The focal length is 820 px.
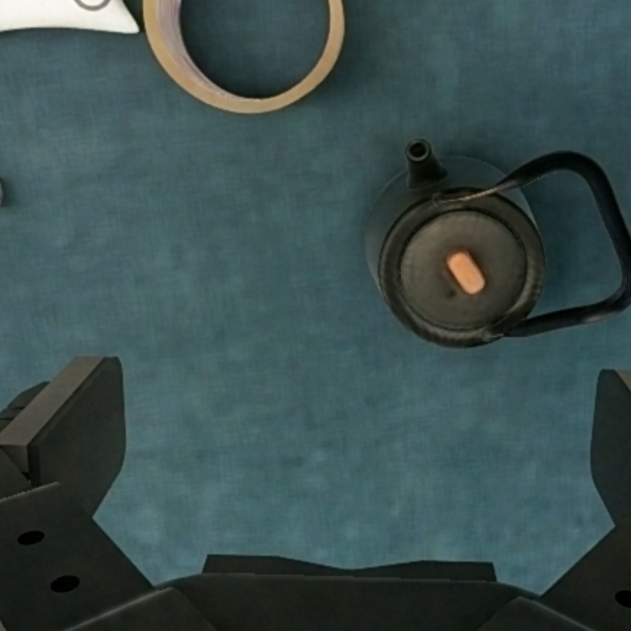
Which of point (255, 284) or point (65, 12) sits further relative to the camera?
point (255, 284)

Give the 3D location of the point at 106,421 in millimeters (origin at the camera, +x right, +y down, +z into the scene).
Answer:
(-35, 18, 143)

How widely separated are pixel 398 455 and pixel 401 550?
0.064 m

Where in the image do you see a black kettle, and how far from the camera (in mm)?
(427, 191), 375 mm

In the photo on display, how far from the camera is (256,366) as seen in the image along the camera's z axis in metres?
0.474

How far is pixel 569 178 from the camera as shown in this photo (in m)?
0.429

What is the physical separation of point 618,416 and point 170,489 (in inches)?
15.89

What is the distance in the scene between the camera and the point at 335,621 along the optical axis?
0.080 meters

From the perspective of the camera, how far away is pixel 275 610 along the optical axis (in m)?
0.082

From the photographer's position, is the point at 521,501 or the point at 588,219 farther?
the point at 521,501

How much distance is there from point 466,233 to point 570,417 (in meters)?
0.157

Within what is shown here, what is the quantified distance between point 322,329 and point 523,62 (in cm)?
18.0

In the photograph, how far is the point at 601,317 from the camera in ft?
1.169

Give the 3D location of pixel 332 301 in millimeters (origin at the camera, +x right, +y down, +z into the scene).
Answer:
(9, -8, 459)

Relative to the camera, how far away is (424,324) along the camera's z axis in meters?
0.389

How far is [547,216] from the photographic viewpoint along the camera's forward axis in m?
0.437

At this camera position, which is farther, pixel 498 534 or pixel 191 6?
pixel 498 534

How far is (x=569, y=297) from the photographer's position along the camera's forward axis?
0.450 m
